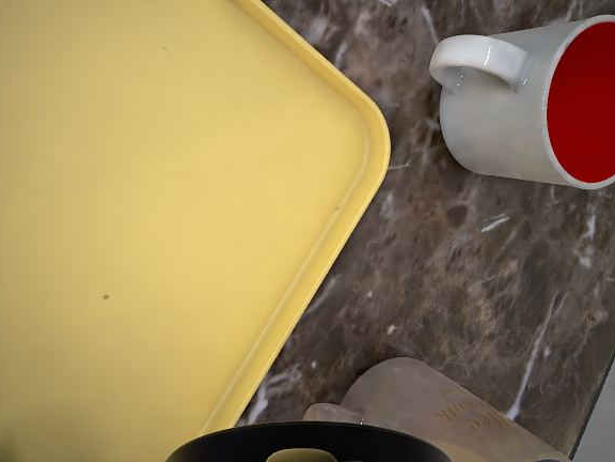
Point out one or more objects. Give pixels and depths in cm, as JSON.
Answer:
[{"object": "small white mug", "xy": [534, 88], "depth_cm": 24.7}]

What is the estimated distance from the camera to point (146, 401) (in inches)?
10.73

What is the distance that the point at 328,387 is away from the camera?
0.33 metres

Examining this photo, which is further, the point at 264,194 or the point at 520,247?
the point at 520,247

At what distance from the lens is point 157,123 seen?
24.7 cm

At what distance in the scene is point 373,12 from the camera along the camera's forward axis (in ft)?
0.94

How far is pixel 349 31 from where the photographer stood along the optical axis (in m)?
0.28

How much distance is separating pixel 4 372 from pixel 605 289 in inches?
16.86

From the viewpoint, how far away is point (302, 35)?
272 mm

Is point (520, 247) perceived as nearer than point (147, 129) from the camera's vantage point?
No

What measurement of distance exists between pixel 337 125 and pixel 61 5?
5.63 inches

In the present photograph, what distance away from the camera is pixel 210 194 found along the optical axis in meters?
0.27

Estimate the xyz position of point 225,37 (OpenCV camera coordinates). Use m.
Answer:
(-0.039, -0.093, 0.253)

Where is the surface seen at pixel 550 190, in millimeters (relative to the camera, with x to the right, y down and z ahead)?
(176, -29, 376)

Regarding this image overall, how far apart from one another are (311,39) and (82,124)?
12.3 centimetres

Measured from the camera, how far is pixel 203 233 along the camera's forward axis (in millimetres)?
267

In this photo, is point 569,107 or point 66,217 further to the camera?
point 569,107

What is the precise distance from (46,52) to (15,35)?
12mm
